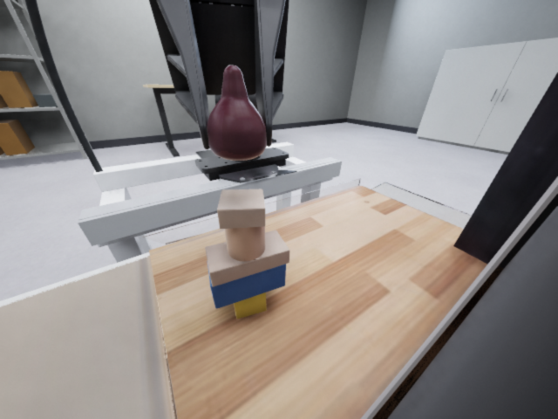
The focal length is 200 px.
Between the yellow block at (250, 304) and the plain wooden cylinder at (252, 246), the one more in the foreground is the plain wooden cylinder.
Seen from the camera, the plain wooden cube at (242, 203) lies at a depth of 5 inches.
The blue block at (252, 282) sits 6 inches from the camera.
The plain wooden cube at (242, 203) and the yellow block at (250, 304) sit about 4 inches from each other.
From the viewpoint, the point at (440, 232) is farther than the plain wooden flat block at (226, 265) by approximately 6 inches.
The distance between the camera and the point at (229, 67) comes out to 4 inches.
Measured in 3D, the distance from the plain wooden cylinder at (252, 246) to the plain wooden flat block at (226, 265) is 1 inch.
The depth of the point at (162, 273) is 9 inches.
